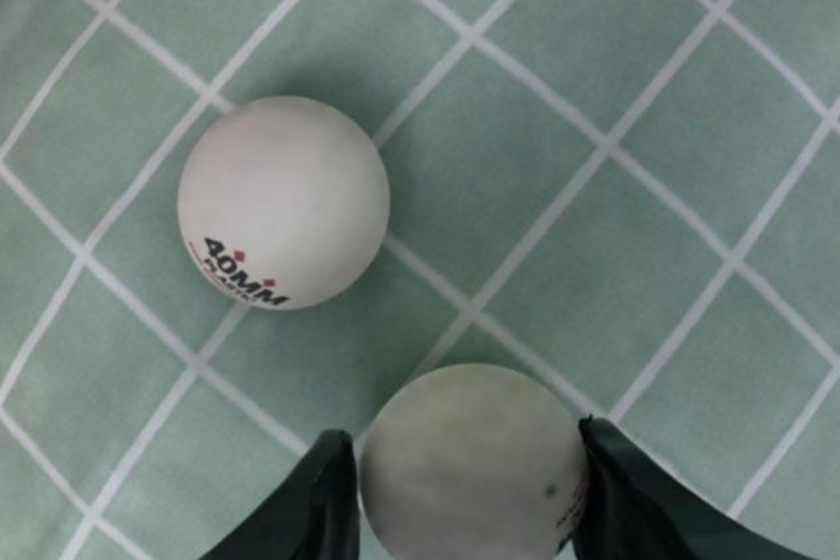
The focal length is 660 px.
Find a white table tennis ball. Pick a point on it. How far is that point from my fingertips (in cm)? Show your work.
Where the fingertips would meet: pixel (472, 463), depth ≈ 12.0 cm
White table tennis ball: pixel (506, 494), depth ≈ 9.5 cm
Ahead = object depth − fingertip depth = 9.5 − 12.0 = -2.5 cm
Right of the fingertips ≈ 0.5 cm
Down from the fingertips ≈ -0.1 cm
Distance = √(ahead² + right² + down²) = √((-2.5)² + 0.5² + (-0.1)²) = 2.6 cm
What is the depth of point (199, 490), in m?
0.140
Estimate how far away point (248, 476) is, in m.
0.141
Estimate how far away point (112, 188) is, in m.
0.138
